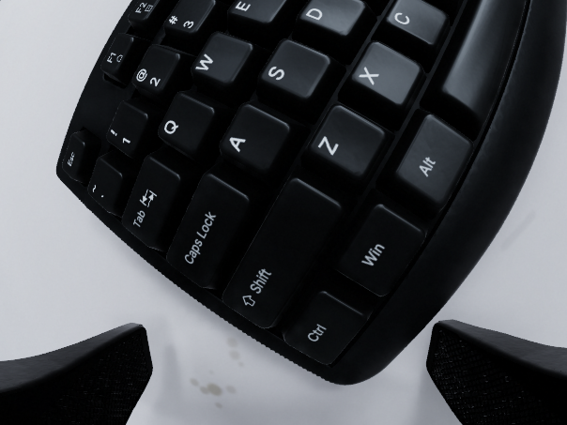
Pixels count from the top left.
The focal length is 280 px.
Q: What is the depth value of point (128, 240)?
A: 80 millimetres.
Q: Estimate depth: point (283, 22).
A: 61 millimetres.
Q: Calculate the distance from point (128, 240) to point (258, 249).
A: 47 millimetres.
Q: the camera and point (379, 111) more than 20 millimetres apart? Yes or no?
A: Yes.
